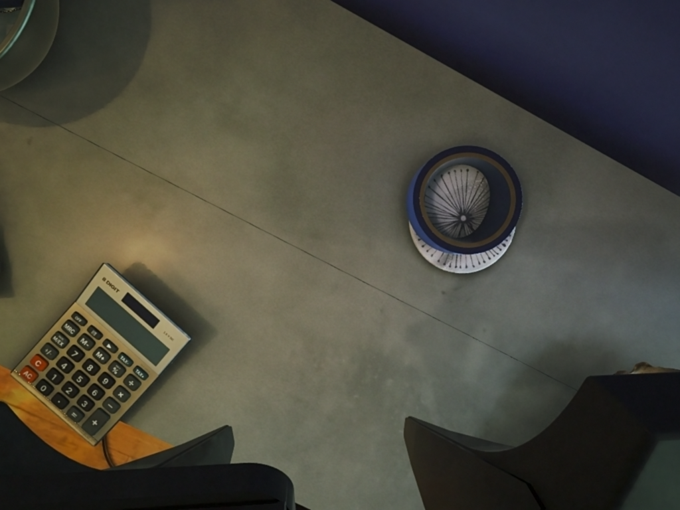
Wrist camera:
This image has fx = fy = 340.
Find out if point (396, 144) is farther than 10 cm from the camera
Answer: yes
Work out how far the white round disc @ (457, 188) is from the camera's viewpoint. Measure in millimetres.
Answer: 327 mm
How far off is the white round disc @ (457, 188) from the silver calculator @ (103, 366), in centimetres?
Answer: 36.2 cm
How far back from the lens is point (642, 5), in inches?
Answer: 9.0 in
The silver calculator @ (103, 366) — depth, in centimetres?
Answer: 30.5 cm
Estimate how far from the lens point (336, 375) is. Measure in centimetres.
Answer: 33.3 cm
